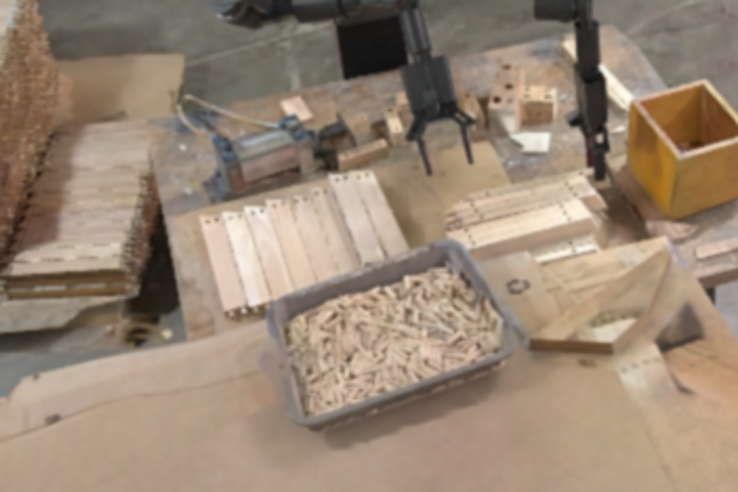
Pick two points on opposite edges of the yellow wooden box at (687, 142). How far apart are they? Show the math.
True span ≈ 25.6 cm
Edges: (670, 88), (709, 207)
Span in pixels = sqrt((709 - 670)^2 + (207 - 88)^2) = 125 px
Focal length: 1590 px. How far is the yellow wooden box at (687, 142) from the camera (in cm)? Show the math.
Depth = focal length * true span / span in pixels = 1590 * 25.6 / 125 = 325.6 cm
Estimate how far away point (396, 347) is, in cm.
277.8
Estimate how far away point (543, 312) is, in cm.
285.8
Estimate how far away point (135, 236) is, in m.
3.92
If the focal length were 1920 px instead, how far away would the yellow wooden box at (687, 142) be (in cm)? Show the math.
Depth = focal length * true span / span in pixels = 1920 * 25.6 / 125 = 393.2 cm
